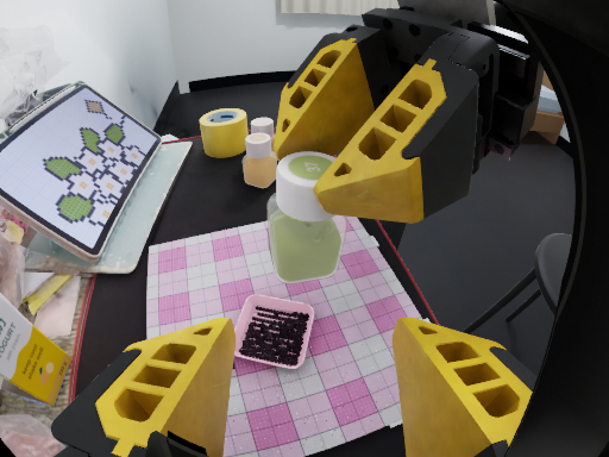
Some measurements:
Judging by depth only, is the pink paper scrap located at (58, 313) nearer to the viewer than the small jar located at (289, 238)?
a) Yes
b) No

b) No

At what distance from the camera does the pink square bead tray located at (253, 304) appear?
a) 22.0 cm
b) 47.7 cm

a) 22.0 cm

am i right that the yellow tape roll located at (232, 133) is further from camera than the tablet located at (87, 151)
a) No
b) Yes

b) Yes

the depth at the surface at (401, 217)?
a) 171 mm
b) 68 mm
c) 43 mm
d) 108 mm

d) 108 mm

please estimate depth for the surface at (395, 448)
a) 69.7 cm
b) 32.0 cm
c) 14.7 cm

c) 14.7 cm

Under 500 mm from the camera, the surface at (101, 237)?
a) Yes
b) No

a) Yes

